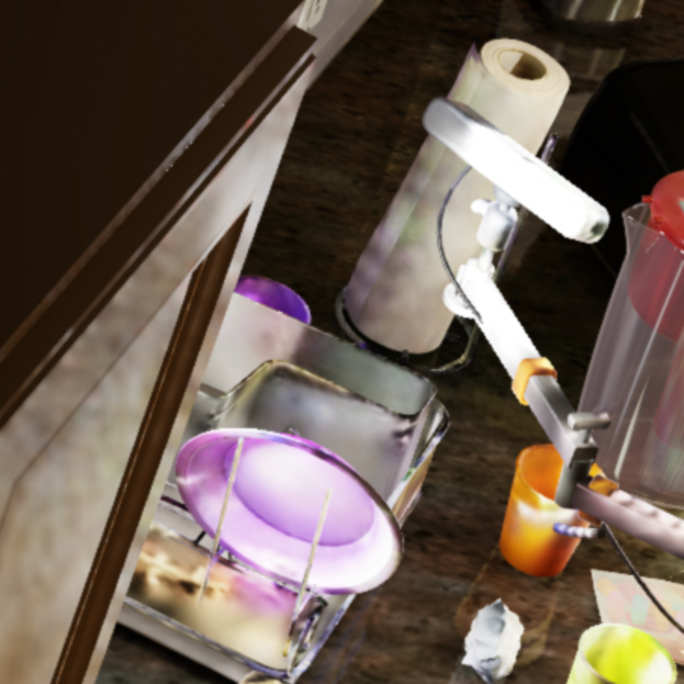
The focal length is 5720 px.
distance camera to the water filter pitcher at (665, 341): 15 ft
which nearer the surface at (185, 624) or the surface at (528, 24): the surface at (185, 624)
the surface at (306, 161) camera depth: 16 ft
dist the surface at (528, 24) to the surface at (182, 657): 4 ft
